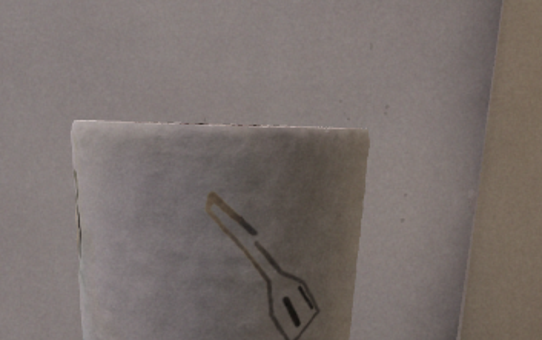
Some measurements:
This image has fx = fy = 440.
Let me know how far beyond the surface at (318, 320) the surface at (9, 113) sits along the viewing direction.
23.8 cm
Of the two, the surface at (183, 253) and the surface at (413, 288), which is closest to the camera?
the surface at (183, 253)
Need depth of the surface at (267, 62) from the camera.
38.6 cm
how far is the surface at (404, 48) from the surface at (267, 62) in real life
11.3 cm
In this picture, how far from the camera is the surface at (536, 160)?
37.7 cm
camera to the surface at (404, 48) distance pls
40.9 cm
